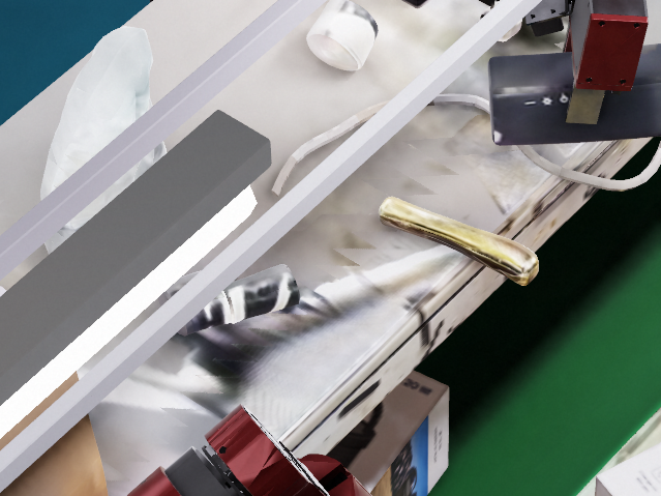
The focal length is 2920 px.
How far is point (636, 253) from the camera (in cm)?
291.8
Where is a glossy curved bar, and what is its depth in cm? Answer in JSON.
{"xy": [443, 230], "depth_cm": 229.0}
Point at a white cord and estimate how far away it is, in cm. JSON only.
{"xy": [592, 181], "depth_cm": 235.2}
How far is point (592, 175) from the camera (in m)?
2.354
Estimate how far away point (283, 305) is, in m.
2.261
